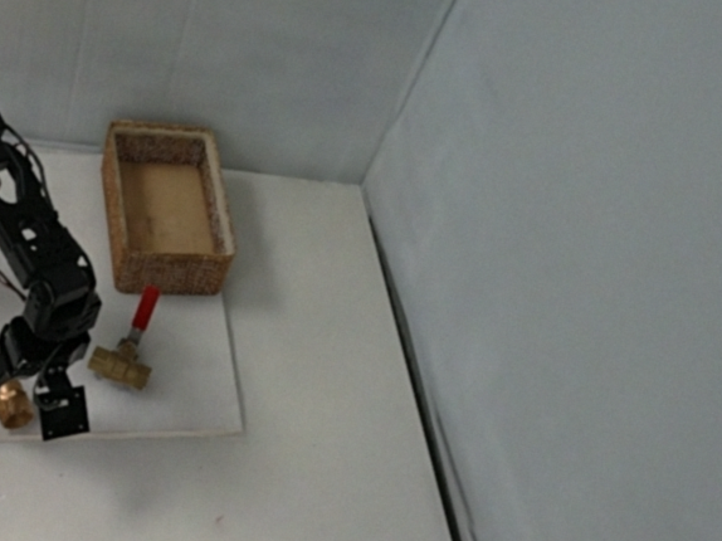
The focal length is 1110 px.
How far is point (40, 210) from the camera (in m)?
0.933
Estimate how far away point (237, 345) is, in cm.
121.1
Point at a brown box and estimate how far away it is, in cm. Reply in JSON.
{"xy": [191, 215], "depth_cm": 129.1}
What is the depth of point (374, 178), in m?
1.400
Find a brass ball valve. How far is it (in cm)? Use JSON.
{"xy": [140, 375], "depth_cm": 110.4}
